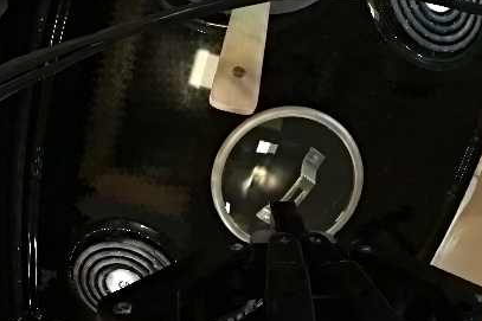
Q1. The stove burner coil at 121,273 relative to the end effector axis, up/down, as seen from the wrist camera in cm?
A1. 18.0cm down

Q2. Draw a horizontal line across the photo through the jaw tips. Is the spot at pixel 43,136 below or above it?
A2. above

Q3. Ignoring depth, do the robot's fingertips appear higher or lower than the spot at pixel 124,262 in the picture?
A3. higher

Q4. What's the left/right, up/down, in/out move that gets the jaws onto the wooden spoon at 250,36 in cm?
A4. 1.2cm left, 9.2cm up, 5.7cm forward

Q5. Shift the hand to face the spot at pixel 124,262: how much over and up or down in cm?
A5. 15.4cm left, 16.2cm down

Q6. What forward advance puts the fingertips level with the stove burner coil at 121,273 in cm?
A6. 20.9cm

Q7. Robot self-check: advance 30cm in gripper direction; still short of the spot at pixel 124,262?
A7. no

